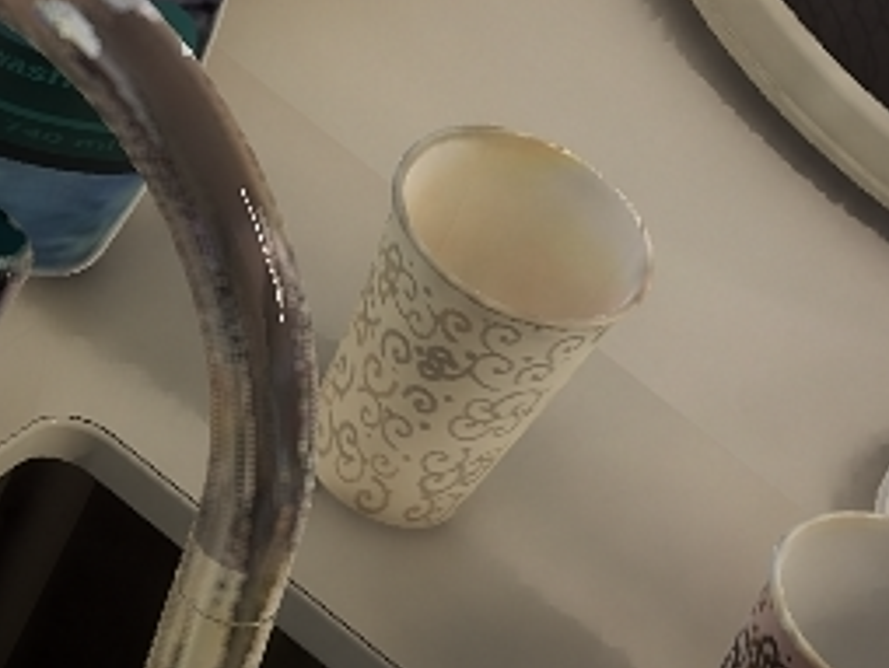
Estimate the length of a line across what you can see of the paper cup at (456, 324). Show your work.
Physical span ≈ 7.4 cm
Edge pixels: (375, 253), (548, 405)
Span in pixels = √((548 - 375)² + (405 - 253)²) = 230 px
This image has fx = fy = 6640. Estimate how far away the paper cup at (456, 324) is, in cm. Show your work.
Distance = focal length · physical span / span in pixels = 6640 · 7.4 / 230 = 213.6 cm
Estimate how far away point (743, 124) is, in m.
2.361
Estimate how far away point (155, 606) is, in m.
2.177
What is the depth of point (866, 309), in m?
2.312
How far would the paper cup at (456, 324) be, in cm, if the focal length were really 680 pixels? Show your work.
Distance = focal length · physical span / span in pixels = 680 · 7.4 / 230 = 21.9 cm
